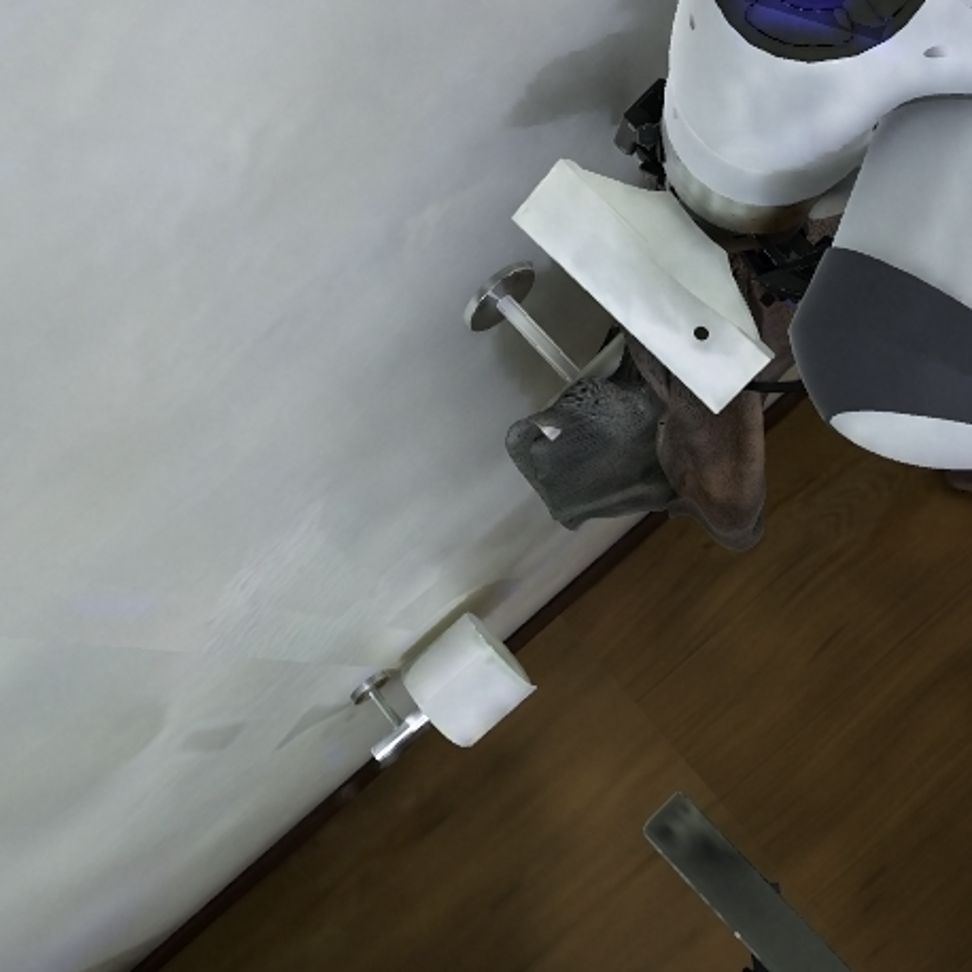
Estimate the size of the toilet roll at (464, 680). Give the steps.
Real span ≈ 11.8 cm
Edge pixels: (432, 643), (500, 720)
Apparent span = √((500 - 432)² + (720 - 643)²) = 103 px
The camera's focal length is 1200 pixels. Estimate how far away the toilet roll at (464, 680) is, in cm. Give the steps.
Distance = focal length × real span / apparent span = 1200 × 11.8 / 103 = 137.5 cm
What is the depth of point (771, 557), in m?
1.774
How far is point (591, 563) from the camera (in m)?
1.711
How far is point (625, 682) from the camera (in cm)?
179.0
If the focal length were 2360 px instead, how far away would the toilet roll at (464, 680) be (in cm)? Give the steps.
Distance = focal length × real span / apparent span = 2360 × 11.8 / 103 = 270.4 cm
